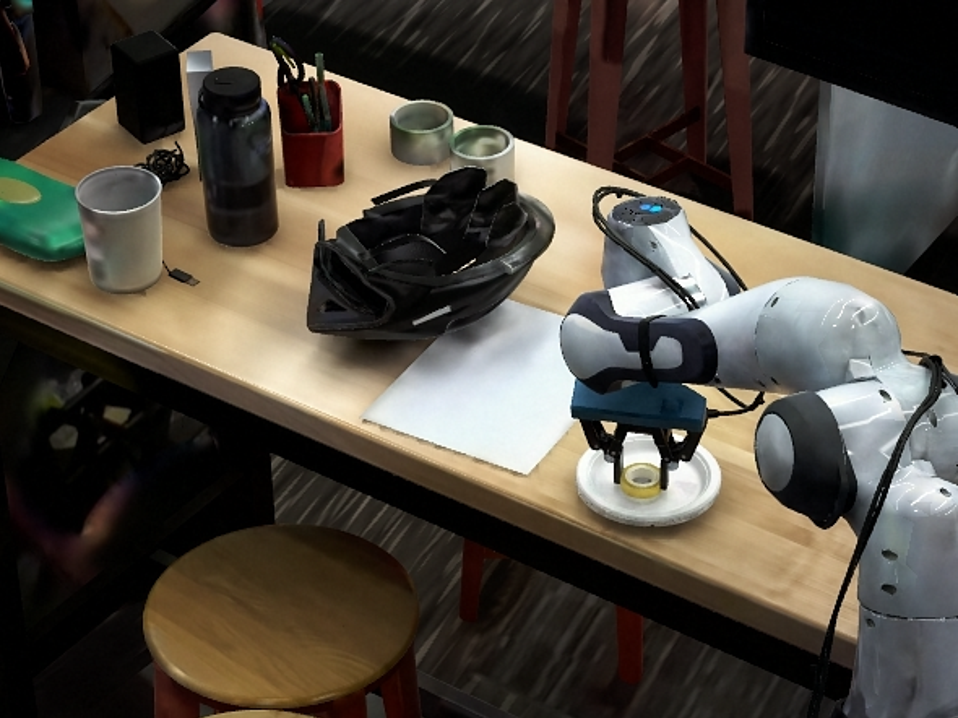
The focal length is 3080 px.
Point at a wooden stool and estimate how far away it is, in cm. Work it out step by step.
Position in the image: (319, 660)
Edges: (149, 651), (414, 651)
Size in the image = 414 - 149 = 265 px
Actual size ≈ 31.0 cm
Distance from the camera = focal length · actual size / size in the image = 3080 · 31.0 / 265 = 360.3 cm
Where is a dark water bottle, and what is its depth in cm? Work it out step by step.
Position in the image: (234, 213)
Edges: (229, 66), (244, 248)
Size in the image = √((244 - 229)² + (248 - 66)²) = 183 px
Actual size ≈ 22.2 cm
Distance from the camera = focal length · actual size / size in the image = 3080 · 22.2 / 183 = 373.6 cm
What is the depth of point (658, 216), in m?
3.050
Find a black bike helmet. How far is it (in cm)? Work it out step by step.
Position in the image: (416, 247)
Edges: (308, 299), (553, 217)
Size in the image = √((553 - 308)² + (299 - 217)²) = 258 px
Actual size ≈ 29.9 cm
Distance from the camera = focal length · actual size / size in the image = 3080 · 29.9 / 258 = 356.9 cm
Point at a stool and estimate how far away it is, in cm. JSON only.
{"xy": [608, 25], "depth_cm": 500.3}
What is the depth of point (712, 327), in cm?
282.2
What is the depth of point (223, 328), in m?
3.571
